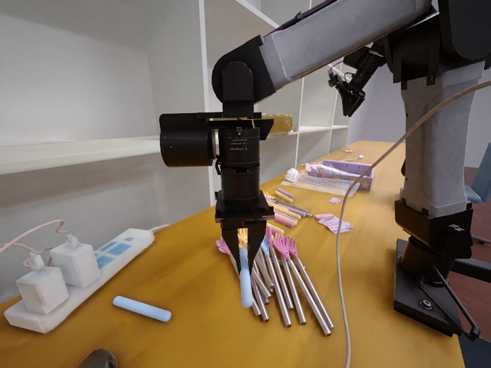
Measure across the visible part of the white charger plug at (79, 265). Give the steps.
Actual span ≈ 7.7 cm
Edge pixels: (65, 242), (89, 282)
Span in the image = √((89 − 65)² + (282 − 242)²) = 47 px
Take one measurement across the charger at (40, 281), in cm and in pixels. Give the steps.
Actual span ≈ 8.8 cm
Edge pixels: (28, 252), (52, 309)
Span in the image = √((52 − 28)² + (309 − 252)²) = 62 px
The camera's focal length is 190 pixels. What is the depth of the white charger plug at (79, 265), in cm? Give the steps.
Depth = focal length × actual span ÷ span in the image = 190 × 7.7 ÷ 47 = 31.1 cm
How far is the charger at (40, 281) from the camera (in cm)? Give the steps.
Depth = focal length × actual span ÷ span in the image = 190 × 8.8 ÷ 62 = 27.0 cm
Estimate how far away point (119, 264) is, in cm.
37.8
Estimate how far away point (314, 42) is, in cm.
20.9
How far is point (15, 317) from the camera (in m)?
0.265
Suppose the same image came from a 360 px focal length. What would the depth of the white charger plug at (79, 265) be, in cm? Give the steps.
Depth = focal length × actual span ÷ span in the image = 360 × 7.7 ÷ 47 = 59.0 cm
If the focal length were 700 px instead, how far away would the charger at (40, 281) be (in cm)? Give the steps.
Depth = focal length × actual span ÷ span in the image = 700 × 8.8 ÷ 62 = 99.4 cm
